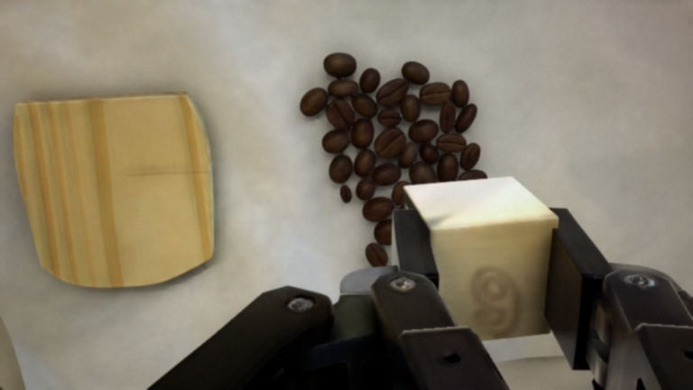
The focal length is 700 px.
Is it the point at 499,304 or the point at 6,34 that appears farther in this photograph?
the point at 6,34

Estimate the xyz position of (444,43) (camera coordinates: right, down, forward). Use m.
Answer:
(0.034, -0.052, 0.241)

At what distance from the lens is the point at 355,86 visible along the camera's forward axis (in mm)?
239

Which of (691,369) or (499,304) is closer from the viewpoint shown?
(691,369)

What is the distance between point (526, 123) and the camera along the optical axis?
0.828 ft

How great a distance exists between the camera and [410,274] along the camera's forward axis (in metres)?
0.13

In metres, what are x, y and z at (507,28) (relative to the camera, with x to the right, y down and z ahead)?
(0.056, -0.057, 0.241)

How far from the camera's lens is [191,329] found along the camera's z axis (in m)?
0.27

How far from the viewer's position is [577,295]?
13.6 cm

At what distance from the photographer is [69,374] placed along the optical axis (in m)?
0.27

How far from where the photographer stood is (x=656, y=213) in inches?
10.23

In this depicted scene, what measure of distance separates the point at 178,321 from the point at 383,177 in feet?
0.32

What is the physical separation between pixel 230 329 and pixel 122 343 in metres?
0.17

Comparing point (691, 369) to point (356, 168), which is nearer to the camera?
point (691, 369)

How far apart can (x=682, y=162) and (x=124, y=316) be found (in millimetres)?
215

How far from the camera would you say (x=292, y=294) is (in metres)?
0.12

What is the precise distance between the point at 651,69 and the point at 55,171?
209mm
